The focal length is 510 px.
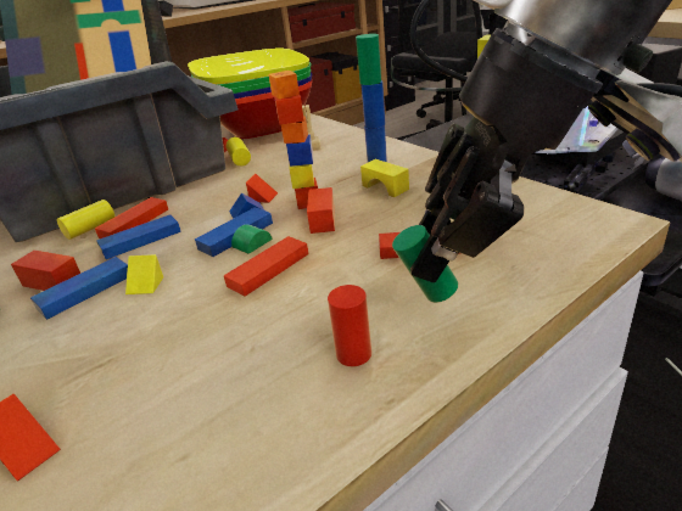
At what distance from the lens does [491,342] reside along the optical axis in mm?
408

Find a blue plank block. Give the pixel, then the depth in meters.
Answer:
(66, 293), 0.510 meters

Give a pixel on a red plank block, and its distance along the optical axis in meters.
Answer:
(269,269), 0.513 meters

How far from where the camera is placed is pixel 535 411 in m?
0.487

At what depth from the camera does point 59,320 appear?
1.639 ft

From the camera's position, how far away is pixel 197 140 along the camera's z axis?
0.734 metres

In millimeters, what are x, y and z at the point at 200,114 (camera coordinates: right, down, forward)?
(-200, -200, 720)

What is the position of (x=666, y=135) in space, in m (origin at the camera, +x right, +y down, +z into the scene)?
(0.187, -0.069, 0.283)

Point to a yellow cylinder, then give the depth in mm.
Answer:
[235,149], 780 mm

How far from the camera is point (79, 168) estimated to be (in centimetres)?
65.3

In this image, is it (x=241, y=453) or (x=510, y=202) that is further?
(x=241, y=453)

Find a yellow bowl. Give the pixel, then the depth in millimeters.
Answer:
[201,69], 942 millimeters

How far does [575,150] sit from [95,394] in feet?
2.520

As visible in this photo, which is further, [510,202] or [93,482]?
[93,482]

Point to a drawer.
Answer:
[588,420]

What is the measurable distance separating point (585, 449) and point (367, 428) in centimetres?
40.3

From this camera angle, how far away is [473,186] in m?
0.335

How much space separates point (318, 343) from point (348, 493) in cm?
13.3

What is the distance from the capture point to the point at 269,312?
474mm

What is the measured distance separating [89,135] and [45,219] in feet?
0.400

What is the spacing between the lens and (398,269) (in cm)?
51.0

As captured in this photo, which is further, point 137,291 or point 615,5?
point 137,291
